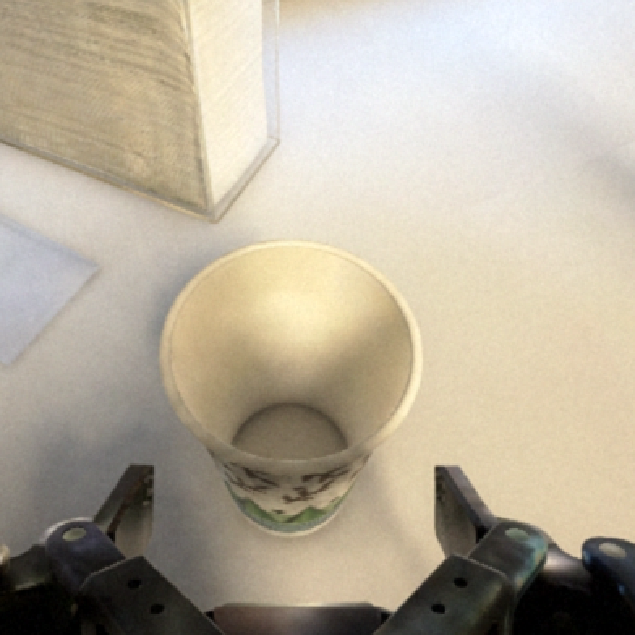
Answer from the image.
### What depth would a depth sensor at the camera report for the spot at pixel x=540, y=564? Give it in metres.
Around 0.139 meters

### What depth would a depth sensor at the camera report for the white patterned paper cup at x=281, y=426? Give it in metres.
Around 0.297 meters

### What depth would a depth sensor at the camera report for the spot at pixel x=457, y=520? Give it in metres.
Around 0.165 meters

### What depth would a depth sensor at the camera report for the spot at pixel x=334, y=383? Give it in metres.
Around 0.279 meters

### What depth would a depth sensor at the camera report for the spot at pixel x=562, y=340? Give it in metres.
Around 0.342 meters

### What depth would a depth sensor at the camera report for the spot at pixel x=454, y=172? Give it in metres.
Around 0.418 meters

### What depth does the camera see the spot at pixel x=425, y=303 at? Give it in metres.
Around 0.352 meters

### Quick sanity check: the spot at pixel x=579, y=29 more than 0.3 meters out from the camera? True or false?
True

